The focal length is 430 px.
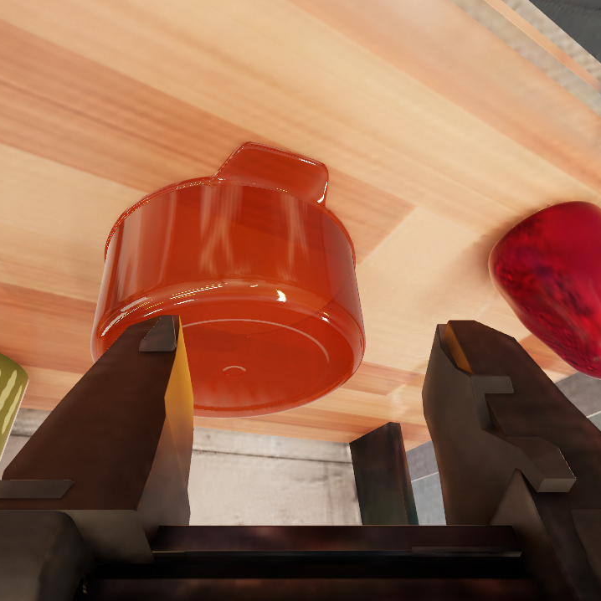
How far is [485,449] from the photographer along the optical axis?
0.064 metres

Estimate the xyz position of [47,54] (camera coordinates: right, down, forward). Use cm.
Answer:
(-5.3, -5.1, 8.8)

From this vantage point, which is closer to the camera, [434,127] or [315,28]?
[315,28]

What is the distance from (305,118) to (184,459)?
8.2cm

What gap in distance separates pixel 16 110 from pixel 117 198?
3.0 centimetres

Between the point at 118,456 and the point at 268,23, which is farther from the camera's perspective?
the point at 268,23

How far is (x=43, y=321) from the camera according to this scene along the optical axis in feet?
0.537

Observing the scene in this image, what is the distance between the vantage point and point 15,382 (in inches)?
7.25

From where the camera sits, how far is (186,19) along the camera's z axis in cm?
8.5

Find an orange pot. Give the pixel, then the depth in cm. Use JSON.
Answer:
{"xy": [172, 251], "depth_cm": 10.3}

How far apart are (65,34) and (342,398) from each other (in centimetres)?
20.9

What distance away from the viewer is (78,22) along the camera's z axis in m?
0.084

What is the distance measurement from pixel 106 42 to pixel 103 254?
2.63 inches

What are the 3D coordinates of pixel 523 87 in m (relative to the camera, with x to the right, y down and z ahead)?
(0.054, -0.052, 0.103)

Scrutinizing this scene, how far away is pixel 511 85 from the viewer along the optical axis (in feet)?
0.337

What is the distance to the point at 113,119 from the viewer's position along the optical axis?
0.331 ft

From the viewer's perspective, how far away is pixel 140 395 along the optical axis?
6.6cm

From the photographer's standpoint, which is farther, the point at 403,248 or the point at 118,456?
the point at 403,248
